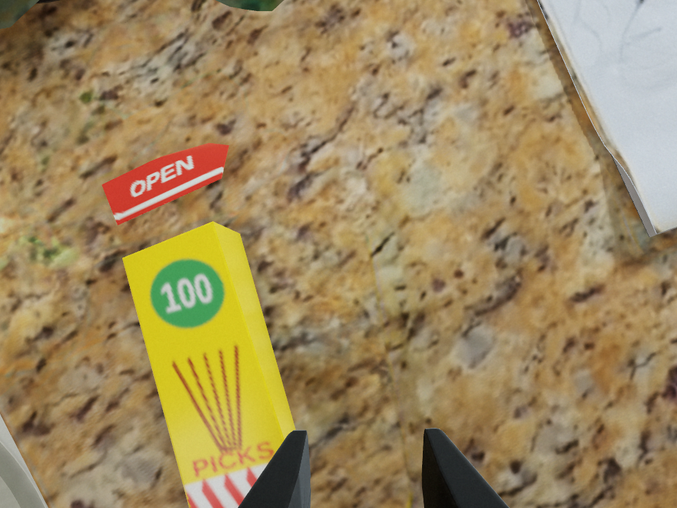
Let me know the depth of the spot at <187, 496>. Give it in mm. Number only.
140
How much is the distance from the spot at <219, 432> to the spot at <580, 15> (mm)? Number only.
169
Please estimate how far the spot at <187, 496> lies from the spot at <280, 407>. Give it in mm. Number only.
33
